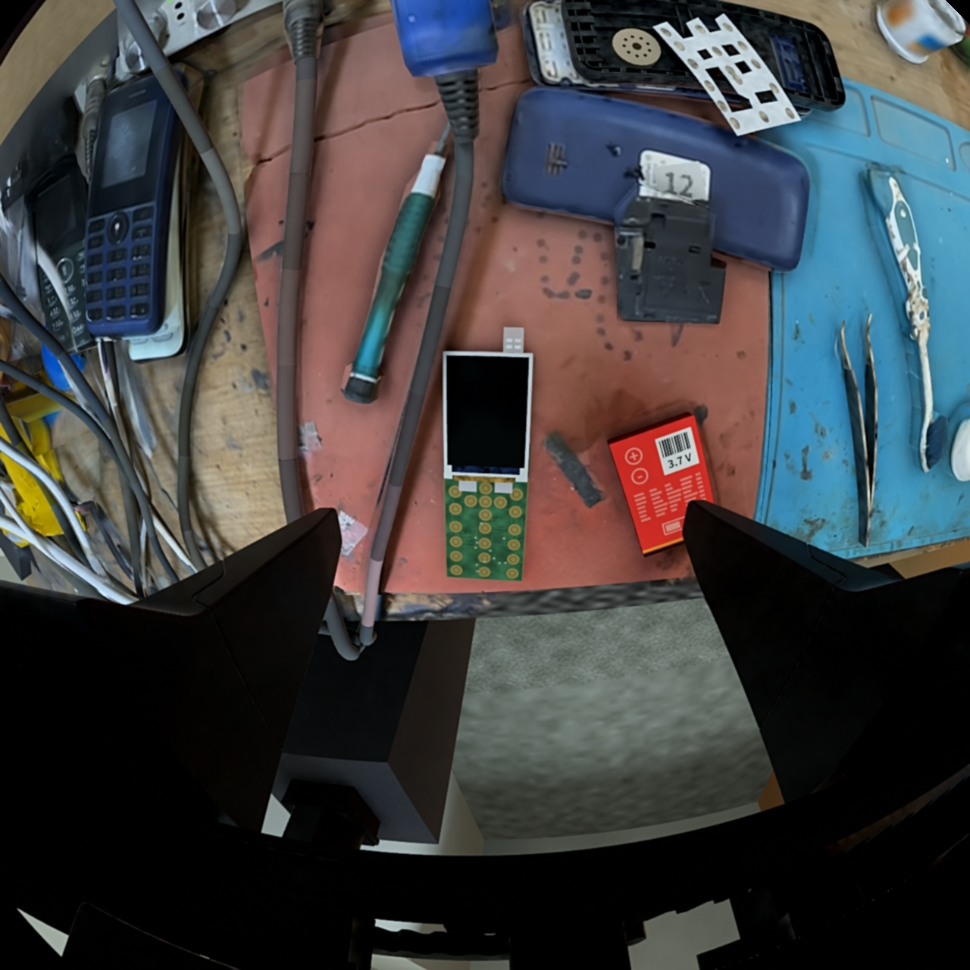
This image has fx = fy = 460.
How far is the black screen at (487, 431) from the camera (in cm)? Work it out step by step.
Real size ≈ 4.7 cm
Edge pixels: (487, 351), (487, 476)
Size in the image = 476 - 351 = 125 px
Distance = focal length * real size / size in the image = 460 * 4.7 / 125 = 17.3 cm
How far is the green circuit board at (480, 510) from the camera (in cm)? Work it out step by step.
Real size ≈ 3.3 cm
Edge pixels: (444, 508), (526, 513)
Size in the image = sqrt((526 - 444)^2 + (513 - 508)^2) = 82 px
Distance = focal length * real size / size in the image = 460 * 3.3 / 82 = 18.5 cm
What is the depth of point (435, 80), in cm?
9.3
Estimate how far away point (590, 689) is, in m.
1.272
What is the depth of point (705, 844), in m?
0.036
